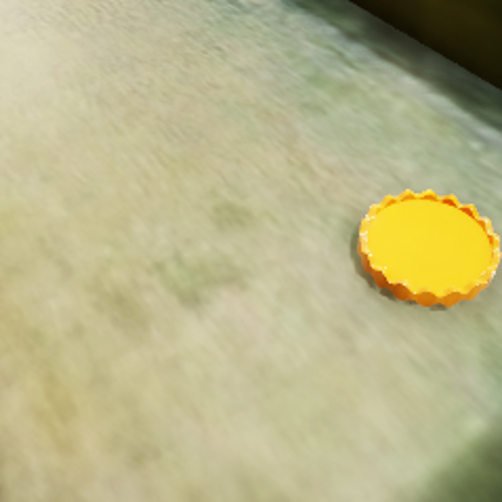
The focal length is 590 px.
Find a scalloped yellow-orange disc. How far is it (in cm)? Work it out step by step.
Position in the image: (402, 238)
Opposite edges: (359, 231), (497, 265)
Apparent size = sqrt((497 - 359)**2 + (265 - 231)**2) = 142 px
Actual size ~ 3.2 cm
Distance from the camera = focal length * actual size / apparent size = 590 * 3.2 / 142 = 13.3 cm
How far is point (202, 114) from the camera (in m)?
0.179
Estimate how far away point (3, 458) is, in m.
0.110
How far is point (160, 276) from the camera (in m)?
0.138
